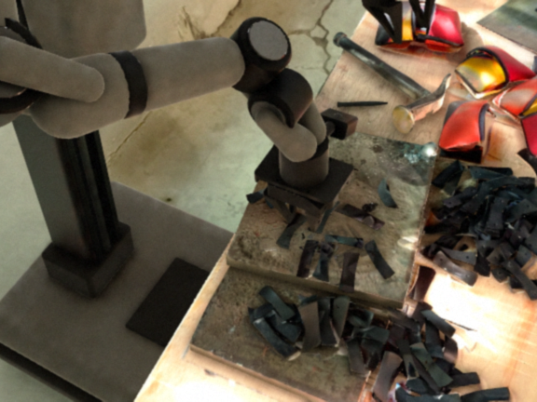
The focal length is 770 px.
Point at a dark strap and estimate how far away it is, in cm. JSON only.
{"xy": [340, 322], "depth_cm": 92.6}
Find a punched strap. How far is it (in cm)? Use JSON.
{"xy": [465, 274], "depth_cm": 99.3}
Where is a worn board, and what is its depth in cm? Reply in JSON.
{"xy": [247, 254], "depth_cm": 99.6}
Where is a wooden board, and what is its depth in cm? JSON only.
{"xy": [225, 314], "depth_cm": 96.1}
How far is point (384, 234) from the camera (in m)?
1.004
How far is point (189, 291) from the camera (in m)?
1.618
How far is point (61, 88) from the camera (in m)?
0.660
